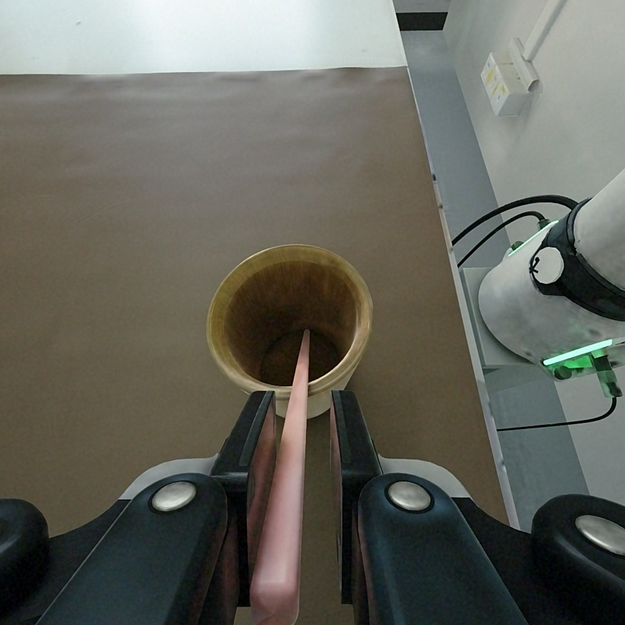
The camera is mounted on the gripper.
depth offset the point at 325,173 relative to the pink chopstick at 273,559: 32 cm
depth offset the point at 319,182 relative to the point at 95,466: 11 cm
depth offset the point at 421,215 relative to the point at 339,357: 8 cm
the point at 182,581/the point at 174,245 farther from lens: the point at 174,245
the point at 421,215 ↔ the pink chopstick at 273,559 distance: 35 cm
